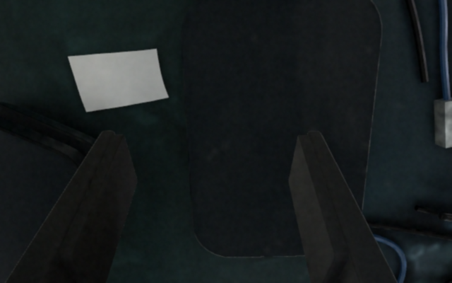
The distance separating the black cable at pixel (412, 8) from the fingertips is 8 inches.
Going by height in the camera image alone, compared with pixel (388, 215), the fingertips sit higher.
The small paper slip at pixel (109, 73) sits 6 inches from the gripper's fingertips.
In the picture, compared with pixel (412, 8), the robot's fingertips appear lower.
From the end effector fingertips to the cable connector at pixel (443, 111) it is 8 inches.
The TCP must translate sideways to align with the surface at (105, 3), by 3 inches left.
